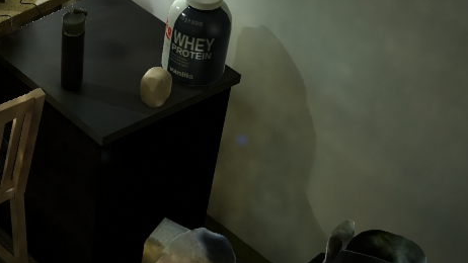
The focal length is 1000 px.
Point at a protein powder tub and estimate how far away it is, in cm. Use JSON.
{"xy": [189, 18], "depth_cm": 298.4}
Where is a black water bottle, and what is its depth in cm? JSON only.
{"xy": [76, 63], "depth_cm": 297.4}
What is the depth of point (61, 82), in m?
3.045
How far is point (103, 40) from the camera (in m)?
3.255
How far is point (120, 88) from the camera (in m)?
3.092
